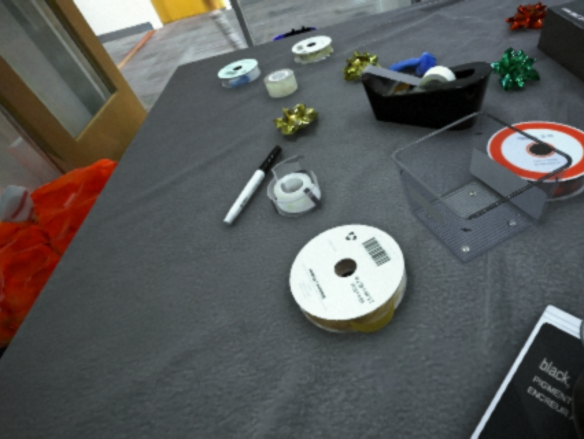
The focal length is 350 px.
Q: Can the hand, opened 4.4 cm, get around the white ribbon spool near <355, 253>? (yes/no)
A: no
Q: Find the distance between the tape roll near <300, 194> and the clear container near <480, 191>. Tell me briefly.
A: Straight line: 18.7 cm.
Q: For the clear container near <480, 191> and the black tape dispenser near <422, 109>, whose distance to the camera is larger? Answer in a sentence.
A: The black tape dispenser is farther.
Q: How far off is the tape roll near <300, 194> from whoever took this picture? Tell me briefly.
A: About 37.9 cm from the camera.
